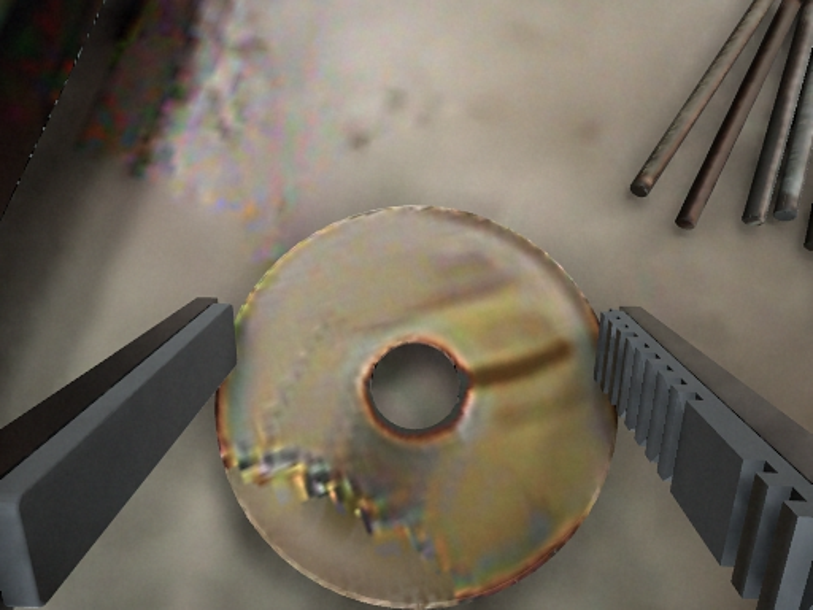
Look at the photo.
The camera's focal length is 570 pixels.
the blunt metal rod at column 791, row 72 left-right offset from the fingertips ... Right 8.5 centimeters
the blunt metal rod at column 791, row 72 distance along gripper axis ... 5.0 centimeters
